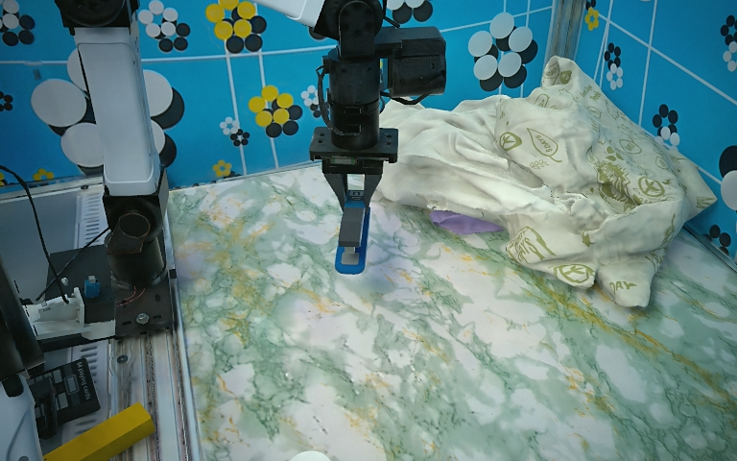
[request] depth check: the yellow box at <98, 449> vs the patterned cloth at <558, 124>, which is farther
[reply] the patterned cloth
[request] Which object has the greater depth, the purple cloth at <451, 222> or the surface at <671, 229>?
[reply] the purple cloth at <451, 222>
[request] What's the 3D distance the yellow box at <98, 449> to the patterned cloth at <558, 124> (millimeters)?
[reply] ~673 mm
[request] How far from the camera would you say the surface at <296, 443> is (millimeters)?
[reply] ~678 mm
